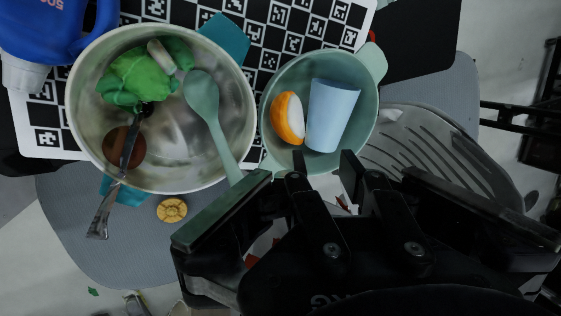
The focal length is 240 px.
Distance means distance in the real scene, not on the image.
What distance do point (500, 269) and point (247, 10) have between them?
0.236 m

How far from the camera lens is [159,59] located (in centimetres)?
17.7

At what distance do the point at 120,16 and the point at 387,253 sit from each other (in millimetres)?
239

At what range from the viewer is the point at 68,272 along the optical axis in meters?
1.088

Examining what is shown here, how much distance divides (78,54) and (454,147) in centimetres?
43.9

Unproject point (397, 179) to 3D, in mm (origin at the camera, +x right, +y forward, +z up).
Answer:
(243, 494, -45)

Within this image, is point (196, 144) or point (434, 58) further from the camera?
point (434, 58)

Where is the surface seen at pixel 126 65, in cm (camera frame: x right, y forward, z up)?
(-11.1, 17.2, 6.7)

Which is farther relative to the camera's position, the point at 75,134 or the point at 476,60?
the point at 476,60

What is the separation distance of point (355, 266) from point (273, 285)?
2.7 cm

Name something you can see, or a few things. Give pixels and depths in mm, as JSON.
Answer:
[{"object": "toy cucumber", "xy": [171, 51], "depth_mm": 190}, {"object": "light blue cup", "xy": [324, 94], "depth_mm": 218}, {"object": "grey utensil", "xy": [99, 231], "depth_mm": 165}, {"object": "round yellow toy", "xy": [173, 207], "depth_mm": 616}, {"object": "green toy", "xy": [148, 82], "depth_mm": 178}, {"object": "light green spoon", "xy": [200, 82], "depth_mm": 217}]

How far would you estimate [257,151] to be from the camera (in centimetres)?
26.9

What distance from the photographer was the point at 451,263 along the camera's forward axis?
3.05 inches

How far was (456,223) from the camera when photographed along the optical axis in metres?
0.107

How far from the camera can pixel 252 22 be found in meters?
0.215

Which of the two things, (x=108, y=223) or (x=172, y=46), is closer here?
(x=172, y=46)

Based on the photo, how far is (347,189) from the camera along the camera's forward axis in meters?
0.153

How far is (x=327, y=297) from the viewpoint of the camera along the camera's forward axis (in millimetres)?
66
